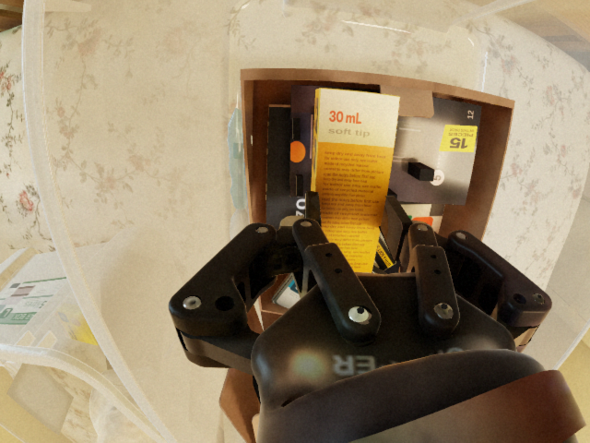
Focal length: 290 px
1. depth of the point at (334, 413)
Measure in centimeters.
Its depth is about 3.8 cm.
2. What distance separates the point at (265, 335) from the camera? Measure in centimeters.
7.5 cm or so.
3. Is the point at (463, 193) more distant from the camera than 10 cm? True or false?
True.
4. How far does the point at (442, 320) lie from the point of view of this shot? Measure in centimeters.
7.0 cm.
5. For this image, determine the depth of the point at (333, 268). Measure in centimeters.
Its depth is about 9.1 cm.
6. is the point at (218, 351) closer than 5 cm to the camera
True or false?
False.
